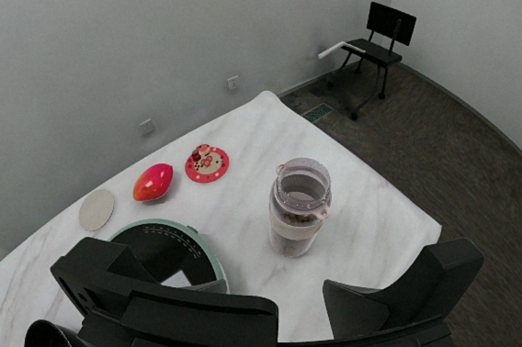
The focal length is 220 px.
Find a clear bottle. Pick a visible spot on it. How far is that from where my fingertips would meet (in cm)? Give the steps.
Where the fingertips would meet: pixel (274, 285), depth ≈ 14.3 cm
Clear bottle: pixel (292, 201), depth ≈ 24.2 cm
Ahead = object depth - fingertip depth = 24.2 - 14.3 = 9.9 cm
Right of the fingertips ≈ 2.3 cm
Down from the fingertips ≈ -4.7 cm
Total distance = √(ahead² + right² + down²) = √(9.9² + 2.3² + (-4.7)²) = 11.2 cm
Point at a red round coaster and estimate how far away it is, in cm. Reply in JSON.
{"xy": [205, 170], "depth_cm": 51.1}
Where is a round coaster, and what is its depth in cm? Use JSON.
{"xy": [96, 204], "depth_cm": 44.8}
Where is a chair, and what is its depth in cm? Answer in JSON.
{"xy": [380, 59], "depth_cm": 155.9}
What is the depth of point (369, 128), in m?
1.686
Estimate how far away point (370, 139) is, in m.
1.598
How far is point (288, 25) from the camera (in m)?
1.451
